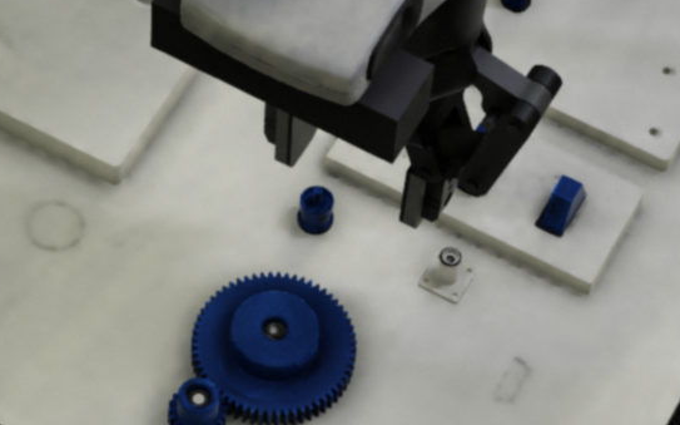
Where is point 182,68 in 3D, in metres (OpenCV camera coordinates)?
(-0.062, -0.057, 1.395)

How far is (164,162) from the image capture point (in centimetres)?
138.8

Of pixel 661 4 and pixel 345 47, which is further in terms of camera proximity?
pixel 661 4

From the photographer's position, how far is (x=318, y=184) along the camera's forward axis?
138.6cm

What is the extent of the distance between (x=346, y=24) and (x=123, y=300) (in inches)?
10.98

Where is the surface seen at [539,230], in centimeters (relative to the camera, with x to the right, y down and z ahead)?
(7.7, 0.7, 137.1)

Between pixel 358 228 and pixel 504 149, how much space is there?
0.531ft

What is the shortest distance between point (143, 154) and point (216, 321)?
86 mm

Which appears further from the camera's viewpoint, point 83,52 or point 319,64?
point 83,52

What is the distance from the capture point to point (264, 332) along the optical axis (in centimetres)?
132.8

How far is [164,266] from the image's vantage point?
1.363 metres

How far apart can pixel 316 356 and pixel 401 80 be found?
23.0 centimetres

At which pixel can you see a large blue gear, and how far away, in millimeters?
(231, 320), 1340 millimeters

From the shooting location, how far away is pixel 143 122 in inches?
54.37

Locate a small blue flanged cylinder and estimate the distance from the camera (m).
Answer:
[312,209], 1.364 m

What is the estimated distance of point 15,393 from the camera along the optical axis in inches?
52.38

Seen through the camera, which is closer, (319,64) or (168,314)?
(319,64)

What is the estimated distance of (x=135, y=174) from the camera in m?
1.384

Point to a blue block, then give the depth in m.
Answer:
(555, 218), 1.367 m

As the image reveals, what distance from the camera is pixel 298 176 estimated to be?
1388 millimetres
